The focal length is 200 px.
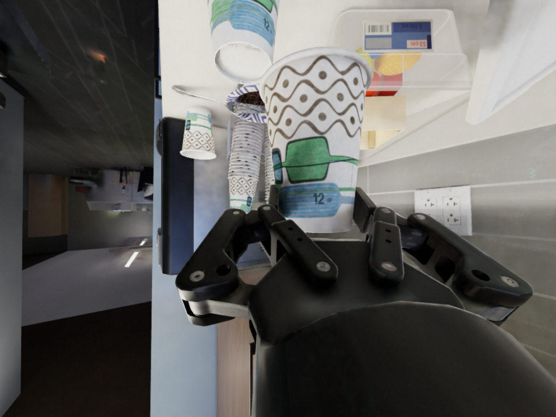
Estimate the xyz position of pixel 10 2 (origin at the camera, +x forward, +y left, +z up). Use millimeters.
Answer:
(270, 366, 281)

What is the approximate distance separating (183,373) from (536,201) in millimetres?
1413

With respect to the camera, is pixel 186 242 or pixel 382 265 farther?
pixel 186 242

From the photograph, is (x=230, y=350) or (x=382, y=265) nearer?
(x=382, y=265)

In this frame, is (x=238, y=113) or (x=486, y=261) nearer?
(x=486, y=261)

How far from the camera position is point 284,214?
15.0 centimetres

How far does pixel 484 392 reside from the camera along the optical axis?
0.030 meters

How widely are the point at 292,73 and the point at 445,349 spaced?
0.488 feet

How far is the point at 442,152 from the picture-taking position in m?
0.491

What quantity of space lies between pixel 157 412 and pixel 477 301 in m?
1.412

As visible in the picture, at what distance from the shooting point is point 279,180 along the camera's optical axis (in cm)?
14.9

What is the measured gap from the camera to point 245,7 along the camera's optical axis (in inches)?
6.60

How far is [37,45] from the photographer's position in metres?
0.338

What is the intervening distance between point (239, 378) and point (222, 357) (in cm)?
25.6

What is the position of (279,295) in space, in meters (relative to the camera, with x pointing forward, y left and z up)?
(0.073, -0.001, -0.032)

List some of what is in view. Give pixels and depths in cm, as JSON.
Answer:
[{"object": "white paper cup", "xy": [194, 147], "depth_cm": 48.1}]

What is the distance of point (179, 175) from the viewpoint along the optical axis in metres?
0.559

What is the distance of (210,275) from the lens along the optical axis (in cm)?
7.8
